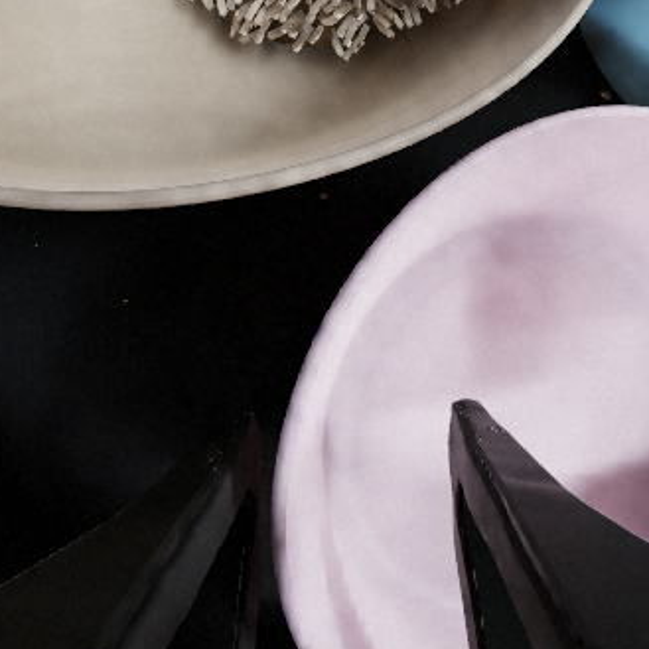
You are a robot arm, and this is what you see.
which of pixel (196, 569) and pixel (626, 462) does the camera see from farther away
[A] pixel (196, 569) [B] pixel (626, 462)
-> B
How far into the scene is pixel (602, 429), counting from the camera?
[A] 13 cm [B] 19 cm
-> A
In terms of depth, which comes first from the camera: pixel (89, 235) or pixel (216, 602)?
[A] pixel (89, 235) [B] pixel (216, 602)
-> B
